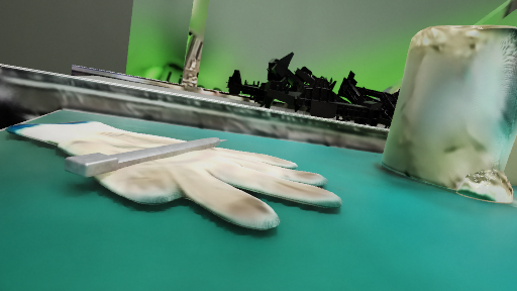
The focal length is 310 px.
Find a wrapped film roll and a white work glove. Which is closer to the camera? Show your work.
Wrapped film roll: at (477, 76), depth ≈ 28.5 cm
White work glove: at (204, 180), depth ≈ 16.5 cm
Compare the depths: 16.5 < 28.5
Closer to the camera: white work glove
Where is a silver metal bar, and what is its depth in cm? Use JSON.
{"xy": [102, 163], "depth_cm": 14.7}
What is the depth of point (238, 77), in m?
0.807
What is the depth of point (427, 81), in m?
0.313
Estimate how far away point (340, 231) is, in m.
0.153
